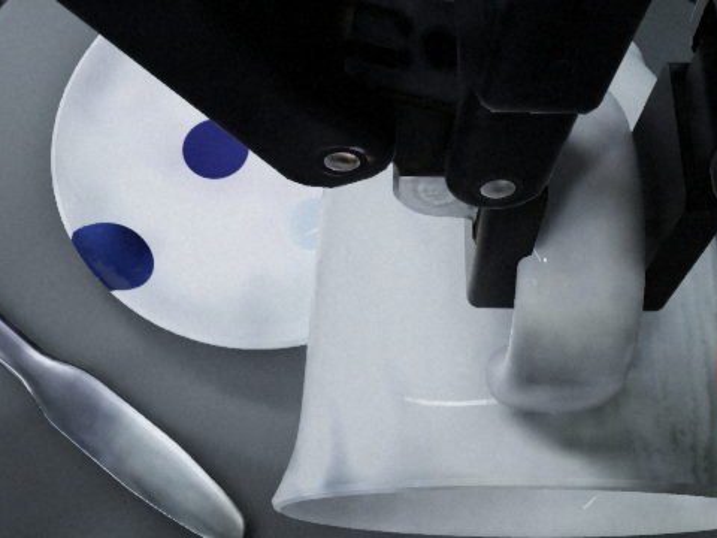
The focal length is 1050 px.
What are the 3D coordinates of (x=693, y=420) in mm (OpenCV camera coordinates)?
(55, 25, 173)

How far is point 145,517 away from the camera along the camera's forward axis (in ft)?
1.071

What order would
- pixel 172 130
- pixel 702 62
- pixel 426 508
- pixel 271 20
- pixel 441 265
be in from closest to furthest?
pixel 271 20 < pixel 702 62 < pixel 441 265 < pixel 426 508 < pixel 172 130

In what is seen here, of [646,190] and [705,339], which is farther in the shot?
[705,339]

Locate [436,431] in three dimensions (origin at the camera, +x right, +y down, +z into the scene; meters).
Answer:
(0.013, 0.026, 0.168)

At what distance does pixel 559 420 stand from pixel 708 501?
0.068 m

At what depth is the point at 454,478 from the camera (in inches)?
6.35

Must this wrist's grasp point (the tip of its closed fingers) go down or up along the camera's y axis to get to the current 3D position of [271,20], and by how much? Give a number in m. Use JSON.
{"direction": "up", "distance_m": 0.022}

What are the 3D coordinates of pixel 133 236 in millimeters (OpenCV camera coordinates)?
(-74, -11, 343)

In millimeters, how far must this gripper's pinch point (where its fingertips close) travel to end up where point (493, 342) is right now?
18

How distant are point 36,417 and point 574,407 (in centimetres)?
22.4

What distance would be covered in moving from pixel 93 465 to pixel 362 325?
176mm

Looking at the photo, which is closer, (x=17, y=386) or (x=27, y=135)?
(x=17, y=386)

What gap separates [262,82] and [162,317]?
0.758 ft

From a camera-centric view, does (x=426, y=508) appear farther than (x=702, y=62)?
Yes

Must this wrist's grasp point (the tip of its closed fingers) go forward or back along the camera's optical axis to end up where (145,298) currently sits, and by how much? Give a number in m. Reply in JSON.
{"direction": "forward", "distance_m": 0.163}

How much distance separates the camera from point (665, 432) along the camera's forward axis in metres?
0.168

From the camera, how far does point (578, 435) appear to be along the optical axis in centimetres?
16.4

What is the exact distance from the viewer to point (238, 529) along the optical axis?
0.322 m

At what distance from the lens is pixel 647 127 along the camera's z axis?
14.6 cm

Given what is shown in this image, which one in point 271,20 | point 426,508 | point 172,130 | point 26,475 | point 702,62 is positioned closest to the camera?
point 271,20

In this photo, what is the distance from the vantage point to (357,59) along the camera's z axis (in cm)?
11.5

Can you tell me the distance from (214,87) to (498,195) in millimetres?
36

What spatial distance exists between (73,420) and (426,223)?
18.9 centimetres

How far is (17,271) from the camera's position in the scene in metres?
0.351

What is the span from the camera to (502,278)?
0.492 ft

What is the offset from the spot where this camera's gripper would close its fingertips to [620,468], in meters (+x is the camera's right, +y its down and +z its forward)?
(0.009, 0.033, -0.005)
